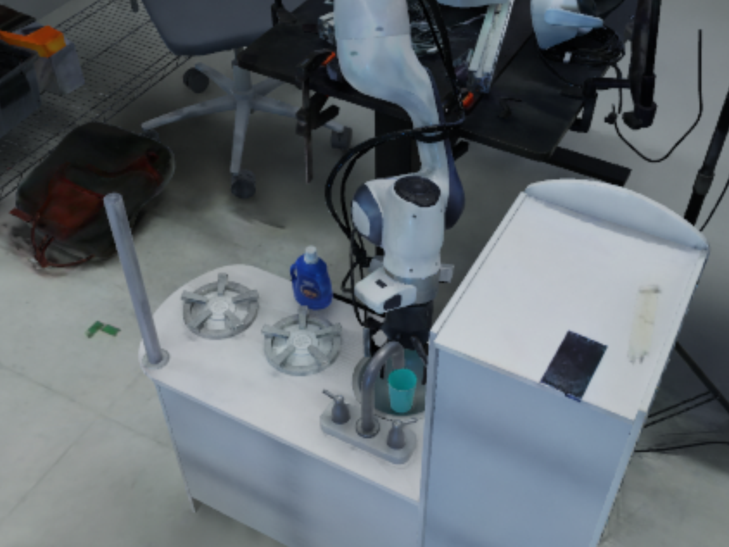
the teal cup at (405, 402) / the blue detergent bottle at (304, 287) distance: 0.27 m.
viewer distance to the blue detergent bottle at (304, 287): 1.50 m.
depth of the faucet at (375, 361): 1.24 m.
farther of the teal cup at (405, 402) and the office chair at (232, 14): The office chair.
